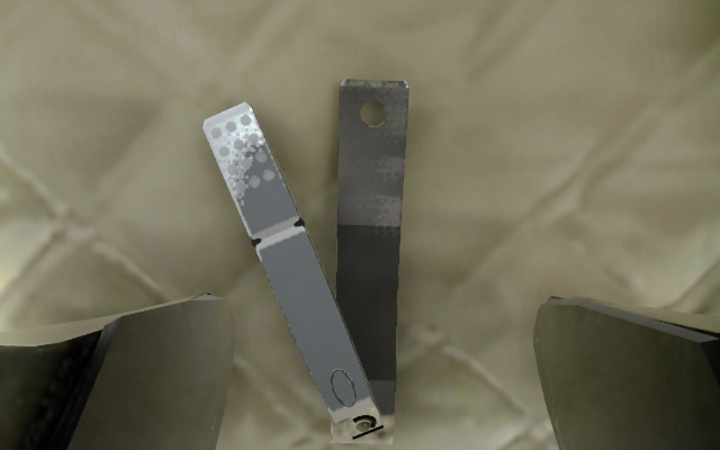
How much distance separates the camera from the large silver nail clipper at column 360, row 379? Answer in centimetres. Digits only.
12.4
What's the range from the camera to the spot at column 90, row 433? Answer in centimetres. Digits only.
6.3
Which sits in front relative to the camera, the spot at column 277, row 183 or the spot at column 46, row 344?
spot at column 46, row 344
is the spot at column 207, row 353 further away than 21 cm from cam
nope
Estimate the camera's range to the spot at column 225, row 169. Answer in centimetres. Digits only.
12.3
which is nearer, the spot at column 291, row 244 or the spot at column 84, row 358
spot at column 84, row 358
What's the length of the vector from the large silver nail clipper at column 360, row 379 to the spot at column 207, row 353? Answer in centimetres. Digits only.
3.2
